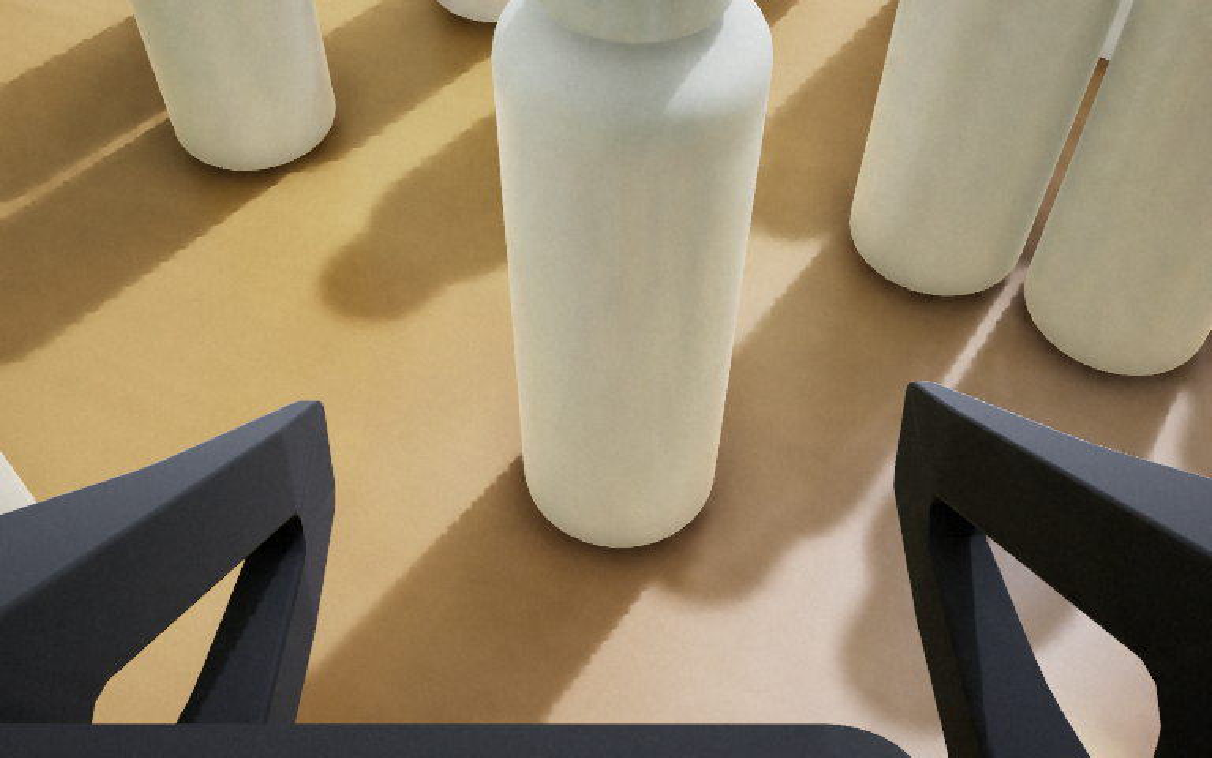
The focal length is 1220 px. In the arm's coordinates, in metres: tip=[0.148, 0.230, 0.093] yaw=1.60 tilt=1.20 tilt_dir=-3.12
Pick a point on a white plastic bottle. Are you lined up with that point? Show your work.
White plastic bottle: at (647, 340)
Where the gripper would land, going straight down: (606, 721)
Gap right in the image ≈ 0.005 m
Gap up in the image ≈ 0.032 m
Image right, in the arm's axes = (cos(yaw), sin(yaw)) = (cos(1.60), sin(1.60)) = (-0.029, 1.000)
Image up, in the arm's axes = (-sin(yaw), cos(yaw)) = (-1.000, -0.029)
Move = gap right × image right + gap up × image up = 0.005 × (-0.029, 1.000) + 0.032 × (-1.000, -0.029) = (-0.032, 0.004) m
New position = tip + move = (0.148, 0.230) + (-0.032, 0.004) = (0.116, 0.234) m
Distance to move = √((-0.032)² + 0.004²) = 0.032 m
Lined up (within 0.02 m)? 0.032 ≥ 0.02, so no
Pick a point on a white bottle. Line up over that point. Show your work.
White bottle: at (1028, 79)
Where the gripper would land, going straight down: (606, 721)
Gap right in the image ≈ 0.074 m
Gap up in the image ≈ 0.094 m
Image right, in the arm's axes = (cos(yaw), sin(yaw)) = (cos(1.60), sin(1.60)) = (-0.029, 1.000)
Image up, in the arm's axes = (-sin(yaw), cos(yaw)) = (-1.000, -0.029)
Move = gap right × image right + gap up × image up = 0.074 × (-0.029, 1.000) + 0.094 × (-1.000, -0.029) = (-0.096, 0.071) m
New position = tip + move = (0.148, 0.230) + (-0.096, 0.071) = (0.052, 0.301) m
Distance to move = √((-0.096)² + 0.071²) = 0.119 m
Already lined up (within 0.02 m)? 0.119 ≥ 0.02, so no
